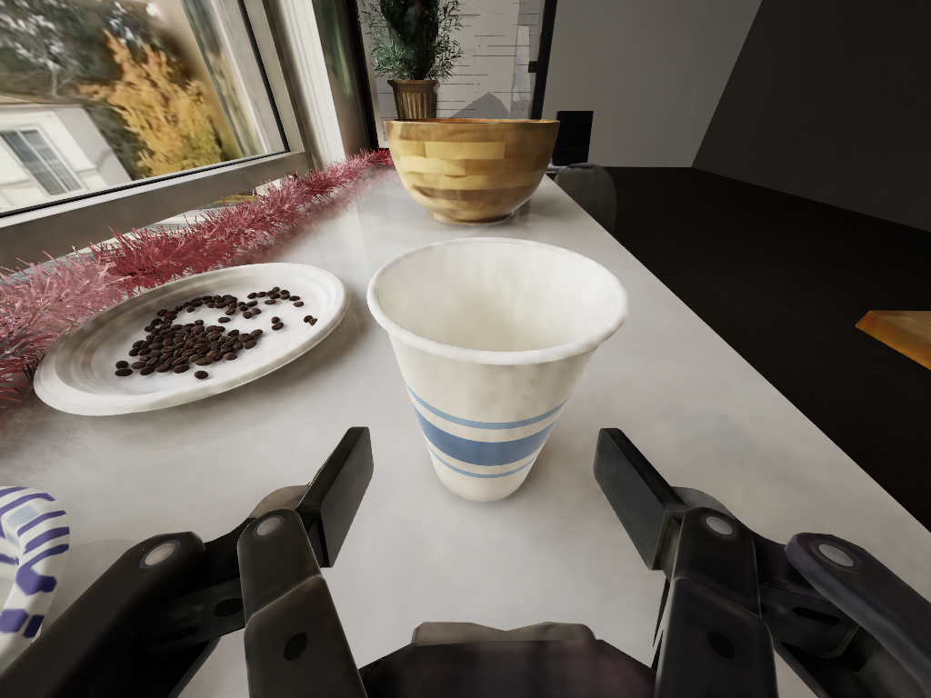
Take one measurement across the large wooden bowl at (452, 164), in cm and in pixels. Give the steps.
Physical span ~ 24.4 cm
Edges: (397, 171), (545, 171)
Span in the image = 545 - 397 = 148 px
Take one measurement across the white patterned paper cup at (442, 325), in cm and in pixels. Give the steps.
Physical span ~ 8.0 cm
Edges: (370, 280), (566, 403)
Span in the image = sqrt((566 - 370)**2 + (403 - 280)**2) = 231 px
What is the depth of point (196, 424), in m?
0.194
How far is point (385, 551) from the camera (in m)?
0.139
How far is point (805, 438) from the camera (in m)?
0.187
